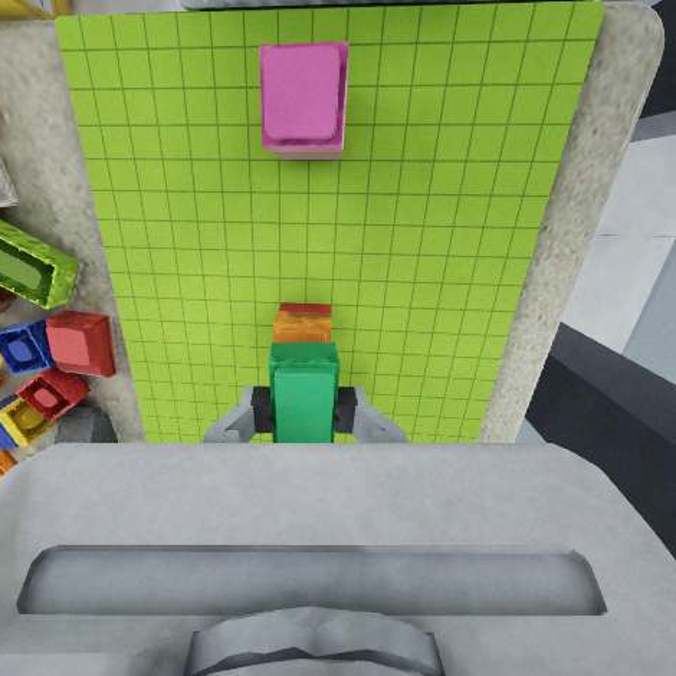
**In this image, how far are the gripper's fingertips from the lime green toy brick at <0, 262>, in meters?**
0.201 meters

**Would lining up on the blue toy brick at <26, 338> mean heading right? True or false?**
false

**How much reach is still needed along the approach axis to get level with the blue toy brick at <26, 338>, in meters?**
0.064 meters

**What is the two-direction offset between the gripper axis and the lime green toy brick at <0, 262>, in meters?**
left: 0.184 meters / up: 0.051 meters

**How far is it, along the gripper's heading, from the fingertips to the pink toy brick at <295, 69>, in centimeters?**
1.2 centimeters

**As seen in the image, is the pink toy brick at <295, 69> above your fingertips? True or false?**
true

